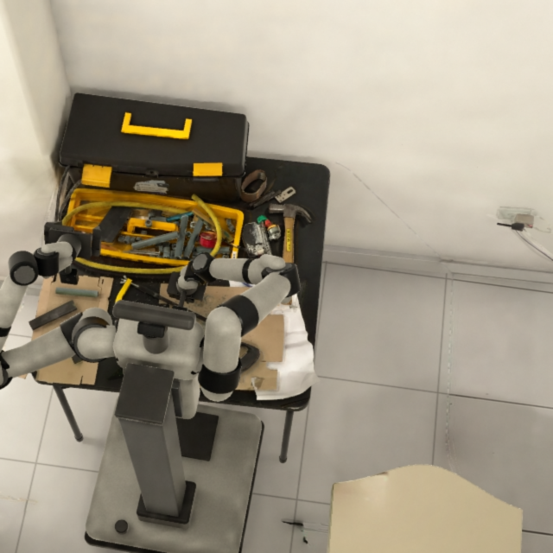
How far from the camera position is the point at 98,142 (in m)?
3.108

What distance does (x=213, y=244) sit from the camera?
3.209 m

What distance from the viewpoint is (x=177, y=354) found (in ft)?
8.359

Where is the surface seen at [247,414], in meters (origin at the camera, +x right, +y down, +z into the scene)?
(-0.092, 0.438, 3.576)

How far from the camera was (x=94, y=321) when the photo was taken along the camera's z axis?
260.2 centimetres

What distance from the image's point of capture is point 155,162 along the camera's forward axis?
3.089 meters

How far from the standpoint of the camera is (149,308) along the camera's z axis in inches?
96.15

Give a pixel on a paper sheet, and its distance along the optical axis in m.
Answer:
(295, 352), 3.125 m

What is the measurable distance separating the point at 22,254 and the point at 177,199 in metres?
0.782

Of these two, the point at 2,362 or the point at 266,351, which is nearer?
the point at 2,362

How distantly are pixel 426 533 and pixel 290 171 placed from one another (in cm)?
118.9

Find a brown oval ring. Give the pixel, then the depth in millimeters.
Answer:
(251, 177), 3326 millimeters

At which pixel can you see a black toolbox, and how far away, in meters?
(193, 138), 3.123 meters

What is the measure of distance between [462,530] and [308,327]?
0.742 m

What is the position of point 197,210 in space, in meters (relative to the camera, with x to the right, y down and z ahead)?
(-0.228, -0.191, 3.247)

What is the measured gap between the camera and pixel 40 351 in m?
2.676

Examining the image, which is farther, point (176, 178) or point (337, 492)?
point (176, 178)

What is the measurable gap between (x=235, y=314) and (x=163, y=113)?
2.875 feet

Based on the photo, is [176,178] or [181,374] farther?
[176,178]

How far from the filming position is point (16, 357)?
8.761 ft
